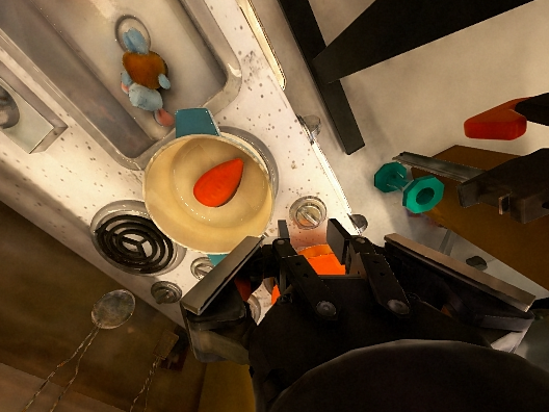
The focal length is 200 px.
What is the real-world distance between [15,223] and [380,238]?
1202 millimetres

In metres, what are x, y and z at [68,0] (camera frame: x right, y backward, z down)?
(-0.236, -0.220, -0.232)

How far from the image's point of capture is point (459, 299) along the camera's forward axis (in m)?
0.084

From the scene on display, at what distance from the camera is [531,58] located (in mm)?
752

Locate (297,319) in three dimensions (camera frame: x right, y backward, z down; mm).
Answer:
(8, -70, 42)

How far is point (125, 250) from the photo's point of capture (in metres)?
0.271

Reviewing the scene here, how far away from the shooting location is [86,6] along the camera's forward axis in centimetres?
22.4

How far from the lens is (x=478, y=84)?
771mm

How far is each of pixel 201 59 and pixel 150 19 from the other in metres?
0.067

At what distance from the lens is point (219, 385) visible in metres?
0.336

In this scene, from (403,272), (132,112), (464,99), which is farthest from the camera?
(464,99)

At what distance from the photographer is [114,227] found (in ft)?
0.830

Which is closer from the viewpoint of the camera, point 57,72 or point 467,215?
point 57,72

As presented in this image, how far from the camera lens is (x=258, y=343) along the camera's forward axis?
6.3 centimetres

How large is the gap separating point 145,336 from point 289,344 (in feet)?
1.251

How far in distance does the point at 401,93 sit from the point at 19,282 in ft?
3.491

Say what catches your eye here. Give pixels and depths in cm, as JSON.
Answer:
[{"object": "orange toy carrot", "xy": [228, 174], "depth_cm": 21.6}, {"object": "teal octagonal-ended stand", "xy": [415, 192], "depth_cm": 70.7}, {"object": "hanging utensil", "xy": [111, 309], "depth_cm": 23.7}, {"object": "stove knob", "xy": [307, 215], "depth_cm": 26.7}, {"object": "cream container", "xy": [255, 195], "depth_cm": 24.6}]

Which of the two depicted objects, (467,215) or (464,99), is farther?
(464,99)
